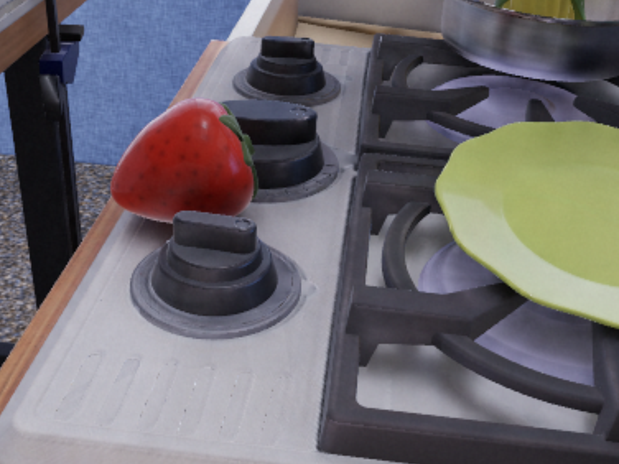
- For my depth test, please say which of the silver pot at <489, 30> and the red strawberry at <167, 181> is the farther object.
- the silver pot
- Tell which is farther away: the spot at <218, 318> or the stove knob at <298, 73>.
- the stove knob at <298, 73>
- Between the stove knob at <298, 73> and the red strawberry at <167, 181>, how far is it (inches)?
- 5.2 in
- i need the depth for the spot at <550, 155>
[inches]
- 10.2 in
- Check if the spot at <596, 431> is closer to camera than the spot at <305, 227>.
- yes
